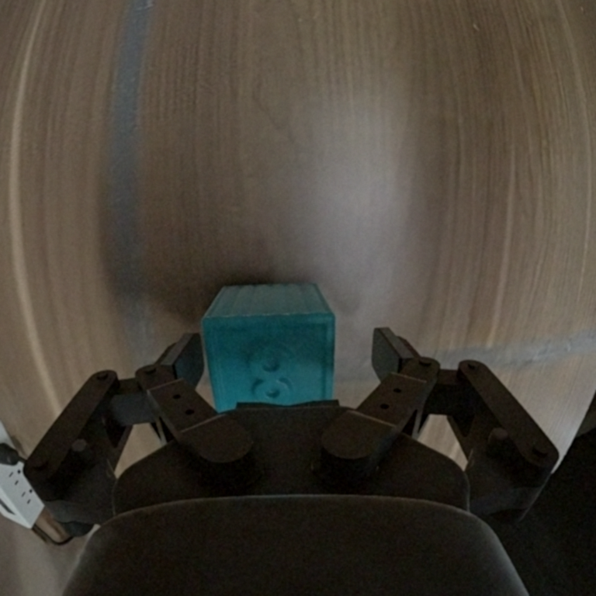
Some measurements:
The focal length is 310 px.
Operator: My fingers need to get to point (34, 237). Left or right, up or down, forward or back, by how much each?
[a] left by 17.2cm, down by 6.3cm, forward by 2.0cm
[b] right by 17.2cm, up by 6.3cm, forward by 2.0cm
[c] left by 17.2cm, up by 6.3cm, forward by 2.0cm
[d] right by 17.2cm, down by 6.3cm, forward by 2.0cm
Robot: [c]
Operator: Give the end-effector-frame move to point (171, 36), all three parts.
[a] left by 7.0cm, up by 18.1cm, forward by 2.2cm
[b] left by 7.0cm, down by 18.1cm, forward by 2.2cm
[c] right by 7.0cm, up by 18.1cm, forward by 2.2cm
[d] right by 7.0cm, down by 18.1cm, forward by 2.2cm
Robot: [a]
Operator: What's the move from fingertips to point (40, 127), per gripper axis?
[a] left by 16.6cm, up by 13.8cm, forward by 2.0cm
[b] right by 16.6cm, up by 13.8cm, forward by 2.0cm
[c] left by 16.6cm, down by 13.8cm, forward by 2.0cm
[d] right by 16.6cm, down by 13.8cm, forward by 2.0cm
Robot: [a]
